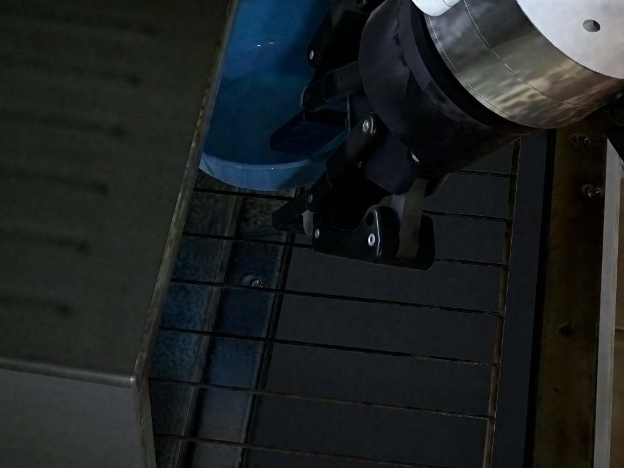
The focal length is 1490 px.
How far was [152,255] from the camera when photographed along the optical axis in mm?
555

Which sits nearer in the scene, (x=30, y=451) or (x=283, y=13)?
(x=30, y=451)

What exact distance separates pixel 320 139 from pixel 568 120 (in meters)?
0.18

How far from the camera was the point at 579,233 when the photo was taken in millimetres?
803

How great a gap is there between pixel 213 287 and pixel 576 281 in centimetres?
19.0

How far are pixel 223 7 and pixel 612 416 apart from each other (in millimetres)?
1362

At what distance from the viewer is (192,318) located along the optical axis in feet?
2.48

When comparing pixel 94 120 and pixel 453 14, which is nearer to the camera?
pixel 453 14

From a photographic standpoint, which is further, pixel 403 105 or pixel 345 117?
pixel 345 117

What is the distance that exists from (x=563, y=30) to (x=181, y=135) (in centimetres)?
17.4

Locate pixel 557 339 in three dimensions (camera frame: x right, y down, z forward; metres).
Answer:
(0.126, 0.054, 0.761)

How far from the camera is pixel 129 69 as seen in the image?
609mm

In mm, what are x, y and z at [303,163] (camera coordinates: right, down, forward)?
(-4, -32, 680)

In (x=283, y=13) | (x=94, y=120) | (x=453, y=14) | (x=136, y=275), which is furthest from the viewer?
(x=283, y=13)

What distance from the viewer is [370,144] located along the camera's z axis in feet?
1.98

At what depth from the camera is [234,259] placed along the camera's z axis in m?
0.78

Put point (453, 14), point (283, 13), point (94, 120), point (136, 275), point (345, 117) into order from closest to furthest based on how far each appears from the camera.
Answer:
point (453, 14) < point (136, 275) < point (94, 120) < point (345, 117) < point (283, 13)

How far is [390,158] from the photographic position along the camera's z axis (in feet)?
1.95

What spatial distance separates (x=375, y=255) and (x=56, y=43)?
15.9cm

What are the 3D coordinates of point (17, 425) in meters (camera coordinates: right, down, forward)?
(-0.111, 0.072, 0.562)

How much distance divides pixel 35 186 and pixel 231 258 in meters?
0.22

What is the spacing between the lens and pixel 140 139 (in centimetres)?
58.7

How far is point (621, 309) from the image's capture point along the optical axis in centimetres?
198.4
